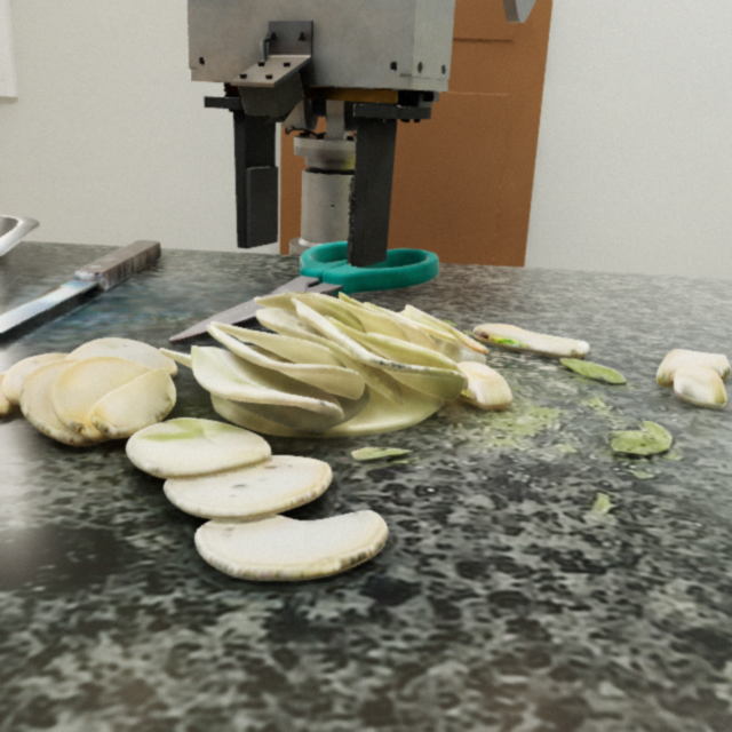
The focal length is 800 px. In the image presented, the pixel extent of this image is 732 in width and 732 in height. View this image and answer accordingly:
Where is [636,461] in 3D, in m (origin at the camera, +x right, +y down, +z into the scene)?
(0.095, 0.034, 0.282)

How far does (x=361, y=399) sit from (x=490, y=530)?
0.091 meters

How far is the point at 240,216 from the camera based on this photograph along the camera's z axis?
46.9 centimetres

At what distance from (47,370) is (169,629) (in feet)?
0.497

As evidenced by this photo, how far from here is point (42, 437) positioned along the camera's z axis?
281 mm

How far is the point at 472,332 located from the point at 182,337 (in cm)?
15.2

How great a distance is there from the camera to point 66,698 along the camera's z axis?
0.535 feet

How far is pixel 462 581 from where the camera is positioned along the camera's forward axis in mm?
208

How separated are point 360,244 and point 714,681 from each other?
0.986ft

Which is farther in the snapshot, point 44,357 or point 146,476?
point 44,357

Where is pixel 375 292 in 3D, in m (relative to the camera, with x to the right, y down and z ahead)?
(0.006, -0.046, 0.504)

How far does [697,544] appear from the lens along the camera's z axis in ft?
0.756

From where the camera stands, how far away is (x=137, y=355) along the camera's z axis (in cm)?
34.4

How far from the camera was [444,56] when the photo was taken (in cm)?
41.1

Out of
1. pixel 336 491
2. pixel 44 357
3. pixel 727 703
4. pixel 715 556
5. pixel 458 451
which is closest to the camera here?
pixel 727 703

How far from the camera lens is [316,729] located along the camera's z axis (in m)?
0.158

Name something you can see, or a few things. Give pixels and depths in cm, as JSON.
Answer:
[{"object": "brown handled kitchen knife", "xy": [144, 253], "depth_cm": 53.6}, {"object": "pale food slice", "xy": [421, 381], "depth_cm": 31.0}]

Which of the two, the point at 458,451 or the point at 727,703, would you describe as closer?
the point at 727,703
